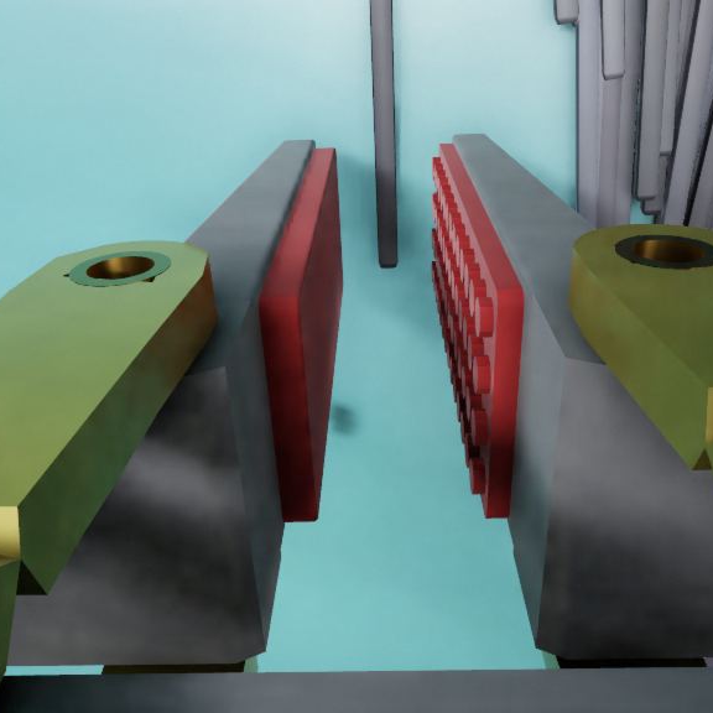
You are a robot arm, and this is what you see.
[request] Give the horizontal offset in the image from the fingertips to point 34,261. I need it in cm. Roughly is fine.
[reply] 6 left
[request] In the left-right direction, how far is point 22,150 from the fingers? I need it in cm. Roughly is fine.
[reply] 6 left
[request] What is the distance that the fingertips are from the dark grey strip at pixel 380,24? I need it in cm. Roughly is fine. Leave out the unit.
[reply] 3
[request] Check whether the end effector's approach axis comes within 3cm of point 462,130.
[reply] Yes
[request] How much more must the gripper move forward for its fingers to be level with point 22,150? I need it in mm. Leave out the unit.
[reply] 18
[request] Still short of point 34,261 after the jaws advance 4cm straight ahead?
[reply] No
